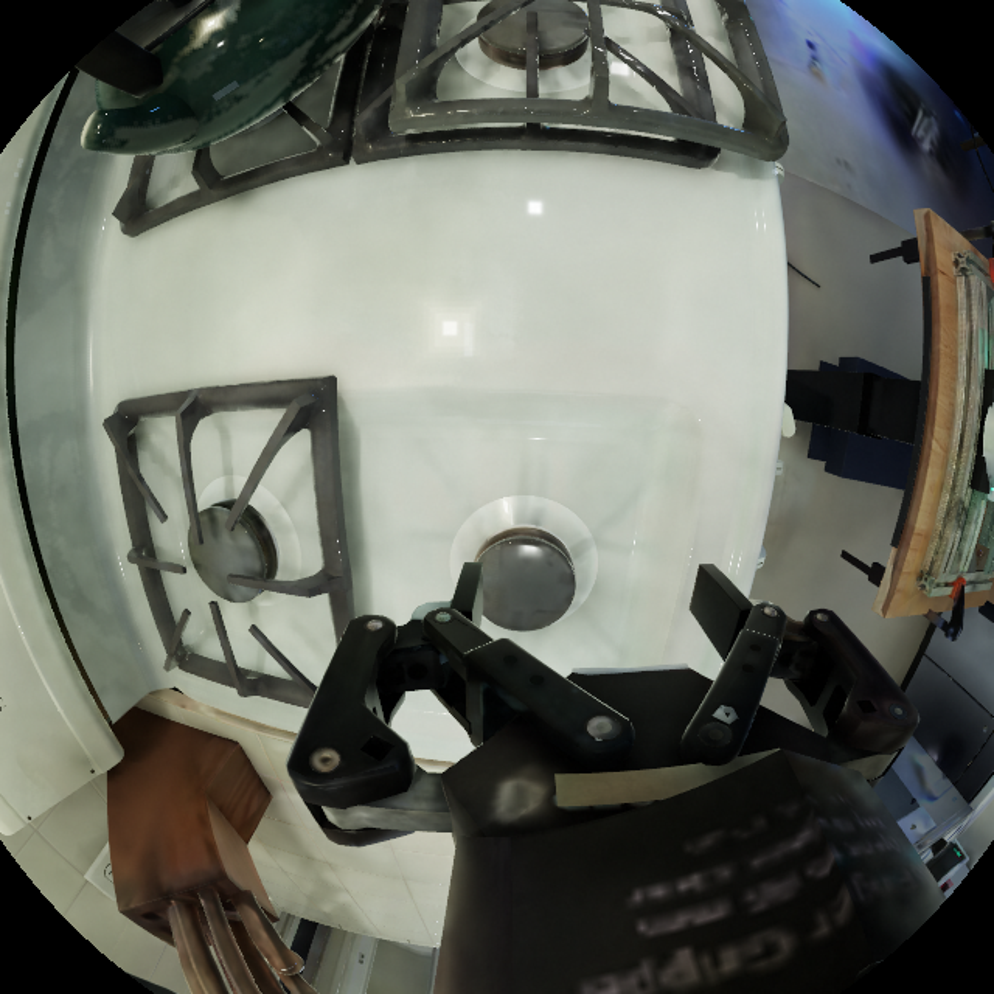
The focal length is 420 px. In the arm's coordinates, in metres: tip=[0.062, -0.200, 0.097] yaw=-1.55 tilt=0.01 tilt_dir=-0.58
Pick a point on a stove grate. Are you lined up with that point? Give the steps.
Stove grate: at (418, 79)
Where the gripper would land: (561, 501)
Error right in the picture ≈ -0.078 m
Error up in the picture ≈ 0.244 m
Picture right, in the arm's axes = (cos(yaw), sin(yaw)) = (cos(-1.55), sin(-1.55)) = (0.021, -1.000)
Picture up, in the arm's axes = (-sin(yaw), cos(yaw)) = (1.000, 0.021)
Move = error right × picture right + error up × picture up = -0.078 × (0.021, -1.000) + 0.244 × (1.000, 0.021) = (0.242, 0.083) m
New position = tip + move = (0.062, -0.200) + (0.242, 0.083) = (0.304, -0.117) m
Distance to move = √(0.242² + 0.083²) = 0.256 m
Lined up (within 0.02 m)? 0.256 ≥ 0.02, so no
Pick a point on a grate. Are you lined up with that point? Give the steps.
Grate: at (308, 395)
Where the gripper would land: (561, 501)
Error right in the picture ≈ -0.149 m
Error up in the picture ≈ 0.073 m
Picture right, in the arm's axes = (cos(yaw), sin(yaw)) = (cos(-1.55), sin(-1.55)) = (0.021, -1.000)
Picture up, in the arm's axes = (-sin(yaw), cos(yaw)) = (1.000, 0.021)
Move = error right × picture right + error up × picture up = -0.149 × (0.021, -1.000) + 0.073 × (1.000, 0.021) = (0.070, 0.151) m
New position = tip + move = (0.062, -0.200) + (0.070, 0.151) = (0.132, -0.049) m
Distance to move = √(0.070² + 0.151²) = 0.166 m
Lined up (within 0.02 m)? 0.166 ≥ 0.02, so no
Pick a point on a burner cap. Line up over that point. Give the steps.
Burner cap: at (517, 594)
Where the gripper would land: (561, 501)
Error right in the picture ≈ -0.027 m
Error up in the picture ≈ -0.052 m
Picture right, in the arm's axes = (cos(yaw), sin(yaw)) = (cos(-1.55), sin(-1.55)) = (0.021, -1.000)
Picture up, in the arm's axes = (-sin(yaw), cos(yaw)) = (1.000, 0.021)
Move = error right × picture right + error up × picture up = -0.027 × (0.021, -1.000) + (-0.052) × (1.000, 0.021) = (-0.053, 0.026) m
New position = tip + move = (0.062, -0.200) + (-0.053, 0.026) = (0.009, -0.174) m
Distance to move = √((-0.053)² + 0.026²) = 0.059 m
Already lined up (within 0.02 m)? 0.059 ≥ 0.02, so no
